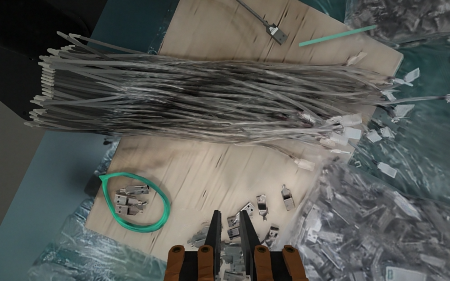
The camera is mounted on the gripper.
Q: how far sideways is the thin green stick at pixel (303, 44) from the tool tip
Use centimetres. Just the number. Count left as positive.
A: -9.4
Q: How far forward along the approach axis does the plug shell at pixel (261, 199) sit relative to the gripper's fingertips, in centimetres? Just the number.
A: 5.4
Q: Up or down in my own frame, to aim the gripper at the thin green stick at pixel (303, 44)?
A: up
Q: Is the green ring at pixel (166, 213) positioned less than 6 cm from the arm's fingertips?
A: no
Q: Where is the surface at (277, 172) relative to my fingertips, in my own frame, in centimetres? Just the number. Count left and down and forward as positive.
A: -6.5, -3.7, 5.9
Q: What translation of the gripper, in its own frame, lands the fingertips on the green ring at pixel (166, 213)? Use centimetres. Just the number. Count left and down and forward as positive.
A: 8.4, 1.6, 5.2
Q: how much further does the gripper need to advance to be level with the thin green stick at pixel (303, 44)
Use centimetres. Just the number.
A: 5.4
